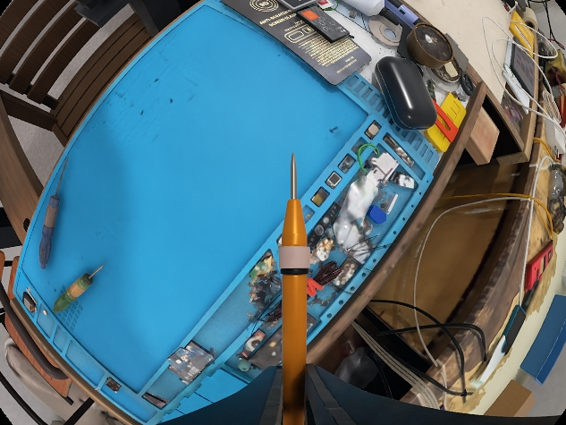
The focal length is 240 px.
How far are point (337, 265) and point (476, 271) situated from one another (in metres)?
0.302

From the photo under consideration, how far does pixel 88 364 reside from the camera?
0.174 m

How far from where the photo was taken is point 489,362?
215 millimetres

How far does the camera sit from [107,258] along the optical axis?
178mm

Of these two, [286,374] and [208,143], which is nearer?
[286,374]

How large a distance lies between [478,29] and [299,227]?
1.589 feet

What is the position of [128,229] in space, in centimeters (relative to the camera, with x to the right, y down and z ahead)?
(-13.8, 1.5, 18.0)

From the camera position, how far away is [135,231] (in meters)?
0.181

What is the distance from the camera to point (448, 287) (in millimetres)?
338

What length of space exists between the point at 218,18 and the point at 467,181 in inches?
23.57

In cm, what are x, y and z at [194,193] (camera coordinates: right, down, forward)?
(-7.3, -1.5, 18.6)

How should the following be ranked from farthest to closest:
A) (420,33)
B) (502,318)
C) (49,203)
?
(502,318) → (420,33) → (49,203)

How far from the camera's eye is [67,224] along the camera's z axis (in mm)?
172

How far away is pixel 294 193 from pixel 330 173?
4.74 inches

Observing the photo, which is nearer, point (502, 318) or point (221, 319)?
point (221, 319)

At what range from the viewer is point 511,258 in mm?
227

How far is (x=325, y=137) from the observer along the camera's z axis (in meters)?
0.196
